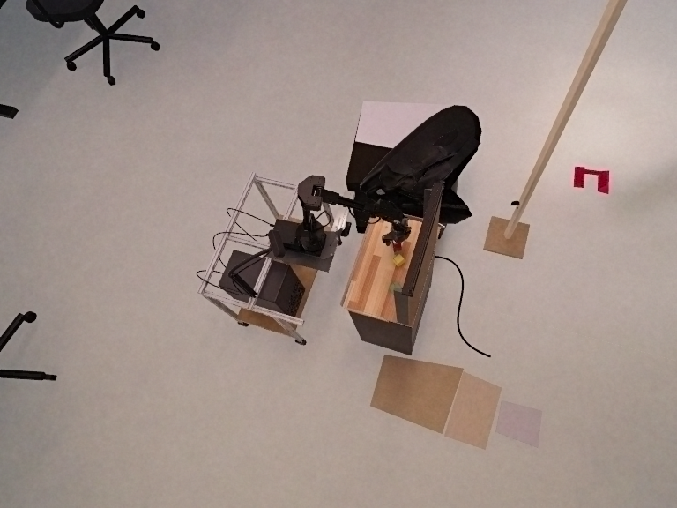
- larger camera distance the point at x=353, y=203 or the point at x=375, y=170: point at x=375, y=170
- the box seen at x=383, y=129 depth value (meters): 1.94
- the point at x=233, y=262 camera range (meters): 1.82
